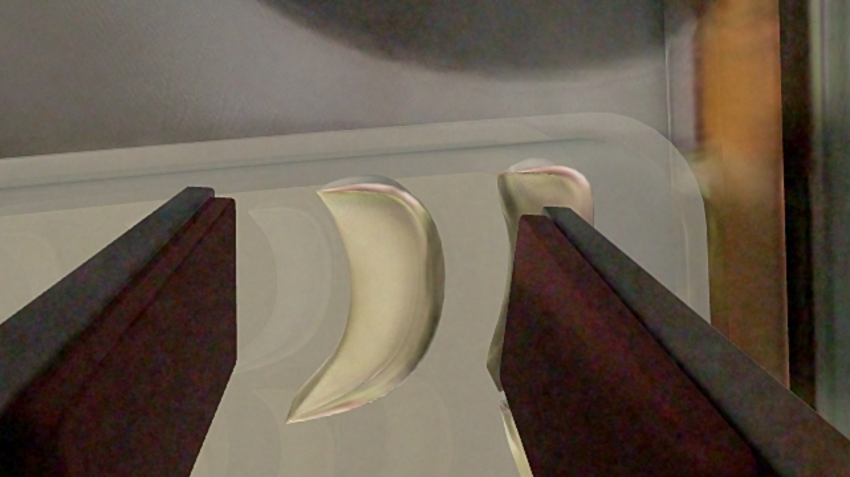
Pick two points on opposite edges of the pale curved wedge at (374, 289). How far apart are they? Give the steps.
Physical size: about 5.3 cm
Opposite edges: (358, 406), (390, 178)
Size in pixels = sqrt((390 - 358)^2 + (406 - 178)^2) = 230 px
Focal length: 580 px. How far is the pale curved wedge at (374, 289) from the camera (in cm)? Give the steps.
Depth = focal length * physical size / size in pixels = 580 * 5.3 / 230 = 13.4 cm
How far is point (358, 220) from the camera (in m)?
0.14
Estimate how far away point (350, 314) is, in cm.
14.8
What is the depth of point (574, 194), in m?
0.14
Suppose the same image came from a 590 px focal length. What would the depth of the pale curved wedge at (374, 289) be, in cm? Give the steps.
Depth = focal length * physical size / size in pixels = 590 * 5.3 / 230 = 13.6 cm
